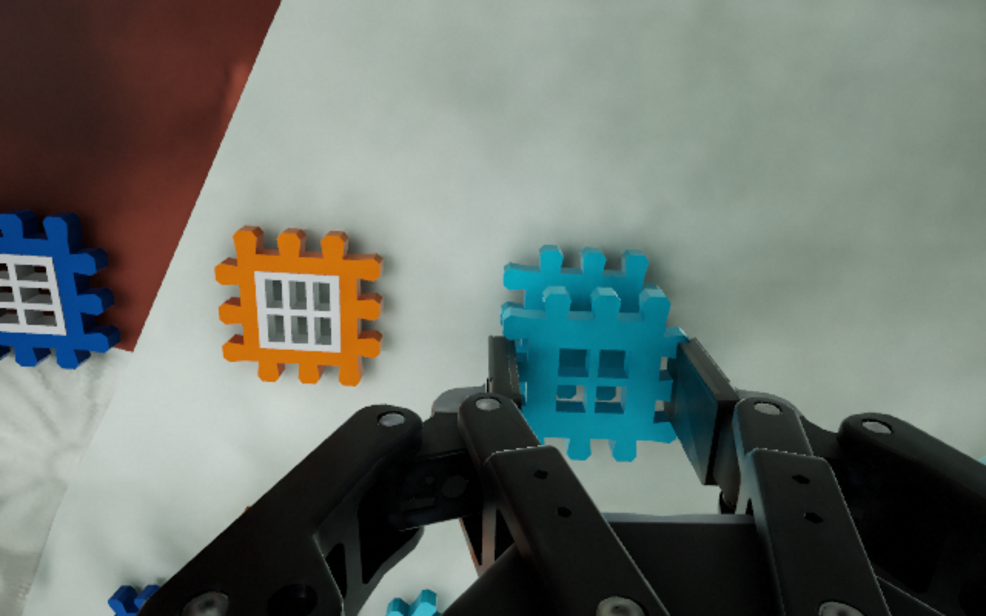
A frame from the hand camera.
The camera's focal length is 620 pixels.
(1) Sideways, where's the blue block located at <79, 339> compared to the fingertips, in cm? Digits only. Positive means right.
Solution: -15.2
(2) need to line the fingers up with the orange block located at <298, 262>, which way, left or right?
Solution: left
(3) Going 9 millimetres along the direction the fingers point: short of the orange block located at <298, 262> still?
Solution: yes
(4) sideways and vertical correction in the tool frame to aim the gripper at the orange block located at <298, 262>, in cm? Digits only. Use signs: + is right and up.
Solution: (-8.3, 2.4)
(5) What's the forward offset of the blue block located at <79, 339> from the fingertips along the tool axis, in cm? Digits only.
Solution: 2.0
